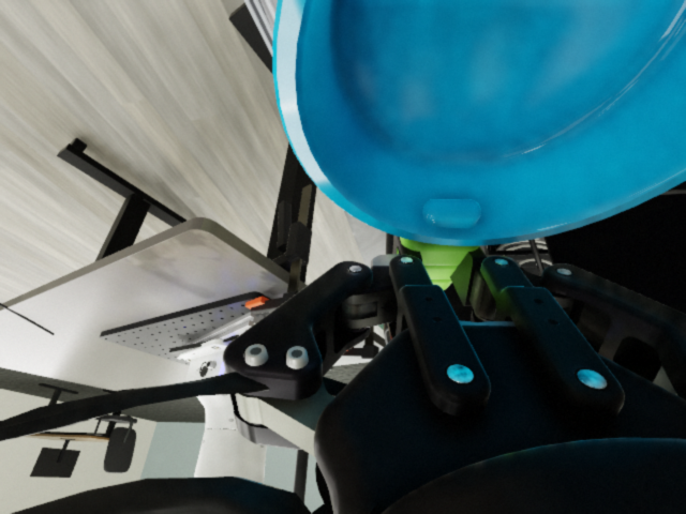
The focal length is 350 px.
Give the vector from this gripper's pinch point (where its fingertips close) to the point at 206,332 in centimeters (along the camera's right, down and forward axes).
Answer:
(-30.5, 15.3, 51.3)

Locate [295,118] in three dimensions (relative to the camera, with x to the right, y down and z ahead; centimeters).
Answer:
(-1.2, -3.4, 8.7)

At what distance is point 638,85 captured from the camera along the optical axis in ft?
0.355

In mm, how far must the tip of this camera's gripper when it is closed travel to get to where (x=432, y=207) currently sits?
46

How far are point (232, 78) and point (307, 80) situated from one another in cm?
117.8

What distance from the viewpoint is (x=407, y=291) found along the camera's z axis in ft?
0.326

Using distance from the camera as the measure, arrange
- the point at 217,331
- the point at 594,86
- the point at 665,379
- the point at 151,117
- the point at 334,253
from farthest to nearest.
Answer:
the point at 334,253 > the point at 151,117 > the point at 217,331 > the point at 594,86 > the point at 665,379

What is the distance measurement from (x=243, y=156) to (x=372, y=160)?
1.343 meters

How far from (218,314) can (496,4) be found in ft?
1.928

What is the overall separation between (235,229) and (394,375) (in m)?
1.785

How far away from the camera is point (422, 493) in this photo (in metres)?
0.043

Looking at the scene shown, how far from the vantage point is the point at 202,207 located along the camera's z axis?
1631 millimetres

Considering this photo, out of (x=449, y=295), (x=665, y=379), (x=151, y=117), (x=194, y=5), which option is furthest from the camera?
(x=151, y=117)

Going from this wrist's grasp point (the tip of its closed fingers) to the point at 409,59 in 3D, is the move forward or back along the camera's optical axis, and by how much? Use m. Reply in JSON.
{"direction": "back", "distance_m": 0.061}

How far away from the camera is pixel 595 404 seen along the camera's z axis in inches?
2.60

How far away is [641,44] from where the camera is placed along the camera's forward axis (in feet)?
0.334

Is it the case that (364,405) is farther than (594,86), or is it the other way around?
(594,86)

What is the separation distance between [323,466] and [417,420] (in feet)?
0.066

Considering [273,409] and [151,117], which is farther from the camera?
[151,117]

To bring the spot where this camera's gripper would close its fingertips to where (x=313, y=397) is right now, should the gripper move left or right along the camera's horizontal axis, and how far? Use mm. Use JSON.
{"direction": "left", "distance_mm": 47}

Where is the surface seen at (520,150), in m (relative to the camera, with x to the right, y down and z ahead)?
(0.067, -0.040, 0.133)

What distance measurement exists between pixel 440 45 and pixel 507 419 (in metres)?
0.100

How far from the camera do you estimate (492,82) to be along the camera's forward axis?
0.113 m

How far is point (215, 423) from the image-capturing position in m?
0.587

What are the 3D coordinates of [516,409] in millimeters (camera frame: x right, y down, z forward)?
(35, 31, 72)

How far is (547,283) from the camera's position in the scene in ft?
0.383
